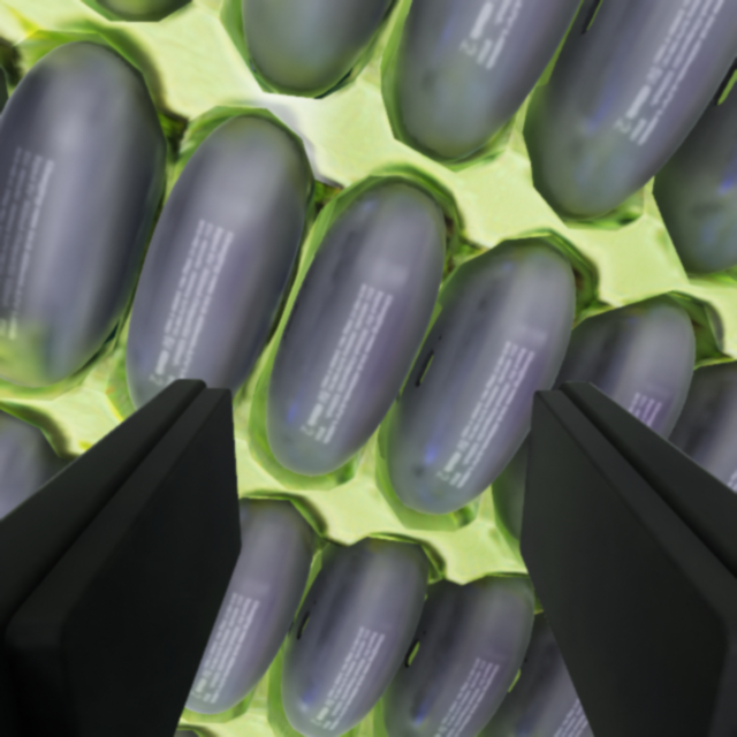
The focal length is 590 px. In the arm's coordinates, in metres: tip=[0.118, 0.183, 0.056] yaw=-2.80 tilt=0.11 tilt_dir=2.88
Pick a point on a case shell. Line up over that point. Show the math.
Case shell: at (340, 389)
Where the gripper would land: (358, 356)
Gap right in the image ~ -0.004 m
Gap up in the image ~ -0.006 m
Image right, in the arm's axes = (cos(yaw), sin(yaw)) = (cos(-2.80), sin(-2.80)) = (-0.942, -0.335)
Image up, in the arm's axes = (-sin(yaw), cos(yaw)) = (0.335, -0.942)
Move = gap right * image right + gap up * image up = -0.004 * (-0.942, -0.335) + (-0.006) * (0.335, -0.942) = (0.002, 0.007) m
Goal = tip + move = (0.118, 0.183) + (0.002, 0.007) = (0.120, 0.190) m
Distance to move = sqrt(0.002**2 + 0.007**2) = 0.007 m
Lined up already (within 0.02 m)? 0.007 < 0.02, so yes
